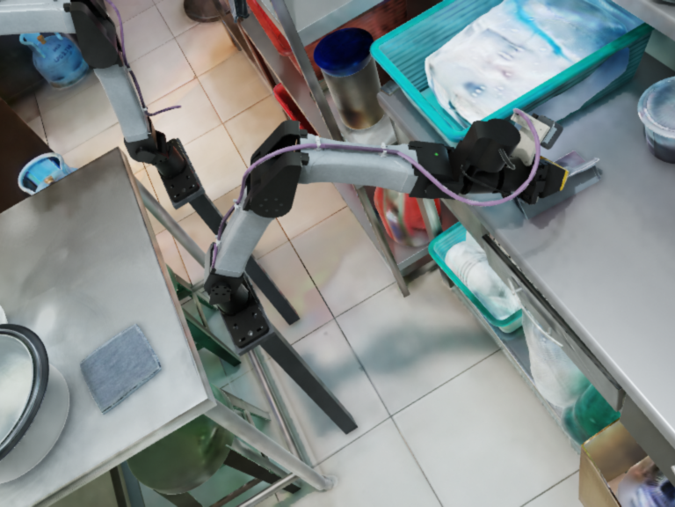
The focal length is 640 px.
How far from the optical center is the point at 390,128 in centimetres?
163.7

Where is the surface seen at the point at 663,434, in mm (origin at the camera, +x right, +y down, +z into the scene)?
(462, 256, 891)

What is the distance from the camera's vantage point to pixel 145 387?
1231 mm

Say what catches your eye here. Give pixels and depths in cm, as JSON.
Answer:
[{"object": "stainless steel table", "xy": [54, 266], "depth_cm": 149.0}, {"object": "blue-grey cloth", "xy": [127, 354], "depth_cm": 127.6}]

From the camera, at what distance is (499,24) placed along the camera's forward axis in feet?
4.114

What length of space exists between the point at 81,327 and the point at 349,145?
77.7 centimetres

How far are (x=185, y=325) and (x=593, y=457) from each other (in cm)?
87.4

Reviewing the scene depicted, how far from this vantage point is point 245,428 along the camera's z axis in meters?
1.364

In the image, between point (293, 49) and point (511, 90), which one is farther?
point (293, 49)

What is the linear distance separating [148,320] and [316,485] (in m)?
0.740

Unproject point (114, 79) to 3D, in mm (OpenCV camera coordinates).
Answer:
(-444, -346, 1281)

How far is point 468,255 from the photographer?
5.645ft

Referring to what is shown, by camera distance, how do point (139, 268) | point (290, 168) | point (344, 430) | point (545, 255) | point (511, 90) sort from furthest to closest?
point (344, 430) → point (139, 268) → point (511, 90) → point (545, 255) → point (290, 168)

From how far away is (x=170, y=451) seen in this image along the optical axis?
5.086 ft

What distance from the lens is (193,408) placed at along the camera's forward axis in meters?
1.181

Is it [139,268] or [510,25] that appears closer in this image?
[510,25]

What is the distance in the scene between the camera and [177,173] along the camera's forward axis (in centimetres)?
150.8

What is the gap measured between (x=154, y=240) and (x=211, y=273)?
0.394 meters
